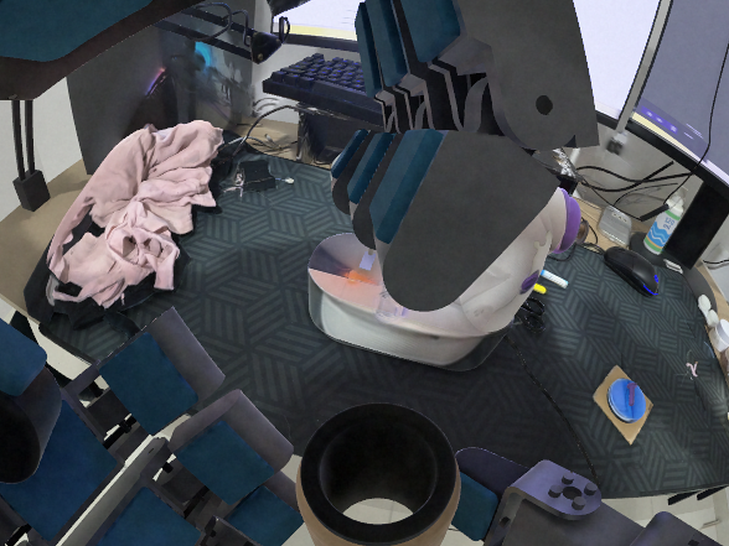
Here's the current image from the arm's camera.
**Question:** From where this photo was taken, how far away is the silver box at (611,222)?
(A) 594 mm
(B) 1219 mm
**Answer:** (A)

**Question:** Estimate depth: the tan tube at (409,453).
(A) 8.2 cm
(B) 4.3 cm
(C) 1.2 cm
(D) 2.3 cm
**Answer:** (A)

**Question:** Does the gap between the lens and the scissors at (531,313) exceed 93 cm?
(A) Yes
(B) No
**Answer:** (B)

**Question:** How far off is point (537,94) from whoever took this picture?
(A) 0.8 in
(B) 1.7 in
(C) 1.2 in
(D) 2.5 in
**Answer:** (B)

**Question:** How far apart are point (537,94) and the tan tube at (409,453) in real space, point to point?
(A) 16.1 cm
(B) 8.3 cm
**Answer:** (B)

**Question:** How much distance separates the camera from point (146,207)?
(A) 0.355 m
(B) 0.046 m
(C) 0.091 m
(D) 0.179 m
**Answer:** (A)

